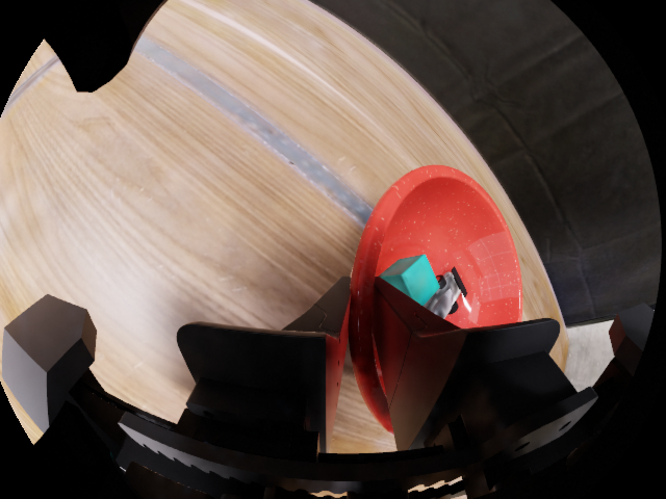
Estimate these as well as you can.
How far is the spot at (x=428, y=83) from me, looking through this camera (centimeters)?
29.9 centimetres.
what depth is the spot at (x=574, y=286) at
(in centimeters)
Close to 43.1 centimetres.
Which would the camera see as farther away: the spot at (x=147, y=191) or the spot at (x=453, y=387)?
The spot at (x=147, y=191) is the more distant one.
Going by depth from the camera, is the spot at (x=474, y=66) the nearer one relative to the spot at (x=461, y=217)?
No
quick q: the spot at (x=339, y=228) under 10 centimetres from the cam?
No
